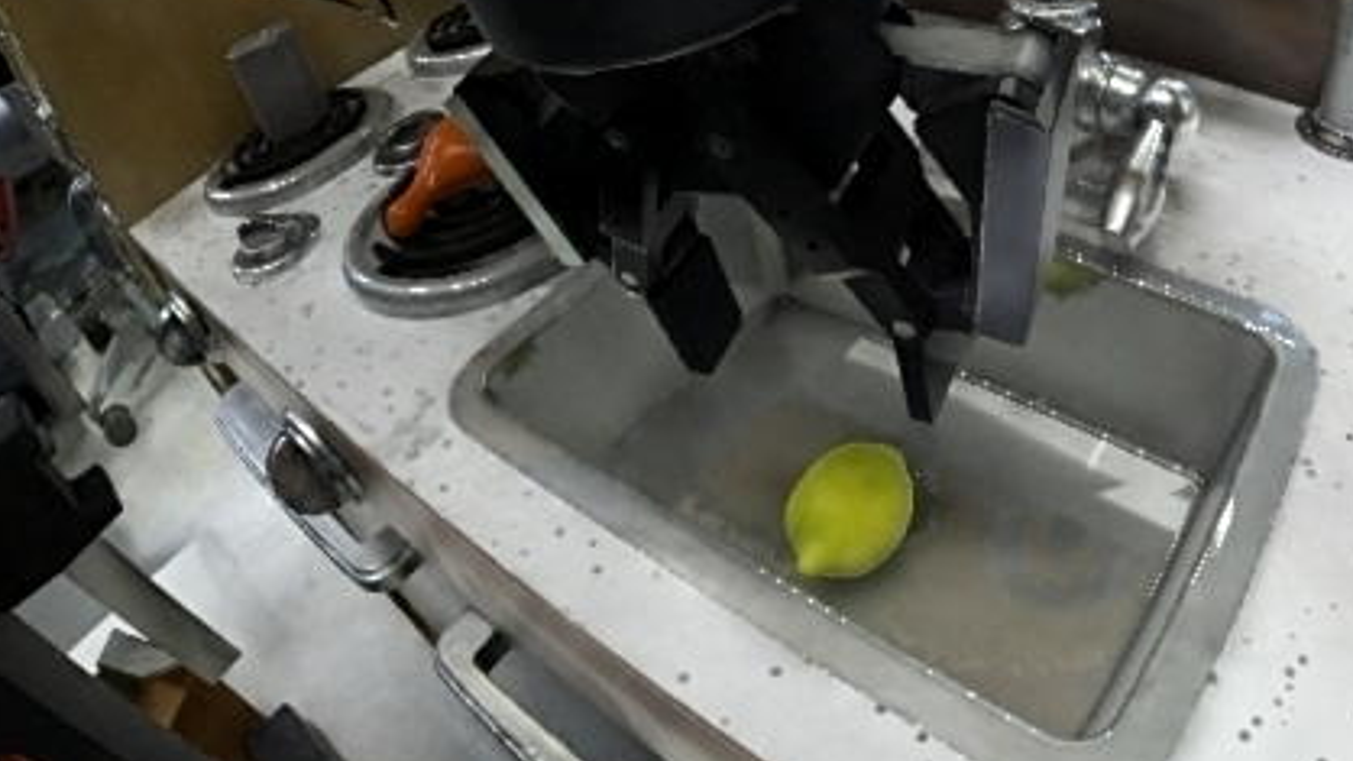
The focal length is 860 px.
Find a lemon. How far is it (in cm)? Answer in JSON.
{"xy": [839, 510], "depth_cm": 26.6}
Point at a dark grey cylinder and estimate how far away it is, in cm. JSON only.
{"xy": [292, 89], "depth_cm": 43.5}
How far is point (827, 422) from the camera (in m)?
0.34
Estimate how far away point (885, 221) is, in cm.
16.8
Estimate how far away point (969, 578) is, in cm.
28.1
